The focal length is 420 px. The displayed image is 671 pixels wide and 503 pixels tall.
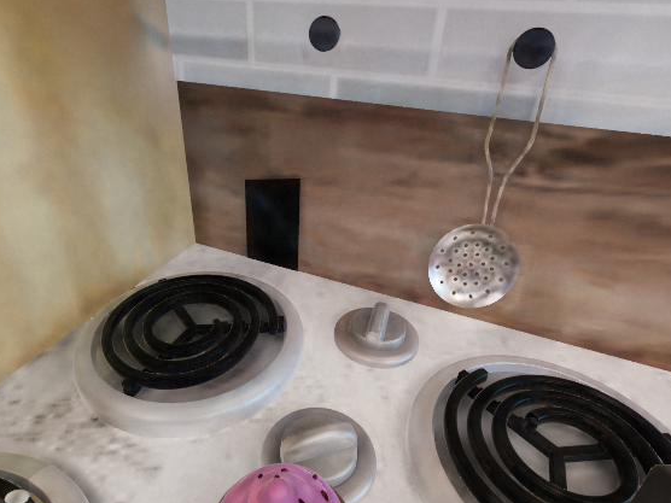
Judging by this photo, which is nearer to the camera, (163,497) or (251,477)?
(251,477)

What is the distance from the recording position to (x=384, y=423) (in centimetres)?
22.0

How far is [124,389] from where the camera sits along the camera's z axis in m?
0.209

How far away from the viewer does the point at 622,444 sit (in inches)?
7.85

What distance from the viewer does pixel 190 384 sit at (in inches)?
8.35

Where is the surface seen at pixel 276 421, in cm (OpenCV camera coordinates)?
(-3.1, 8.9, 21.5)

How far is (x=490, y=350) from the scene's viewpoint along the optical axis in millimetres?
276

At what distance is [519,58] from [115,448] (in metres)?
0.266

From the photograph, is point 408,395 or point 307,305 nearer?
point 408,395

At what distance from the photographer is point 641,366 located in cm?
27.5

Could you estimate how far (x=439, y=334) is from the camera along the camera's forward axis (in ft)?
0.936

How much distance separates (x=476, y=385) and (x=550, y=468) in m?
0.048

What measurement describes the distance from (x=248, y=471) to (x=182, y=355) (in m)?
0.074

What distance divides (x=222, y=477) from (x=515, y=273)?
202mm

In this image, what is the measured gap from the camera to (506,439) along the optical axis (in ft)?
0.644

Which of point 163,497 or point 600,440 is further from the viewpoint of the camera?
point 600,440

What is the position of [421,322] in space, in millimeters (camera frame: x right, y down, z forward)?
(58, 50, 295)

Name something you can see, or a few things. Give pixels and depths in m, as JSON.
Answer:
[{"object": "stove knob", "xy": [372, 328], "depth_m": 0.257}, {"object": "silver utensil", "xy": [494, 285], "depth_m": 0.275}]
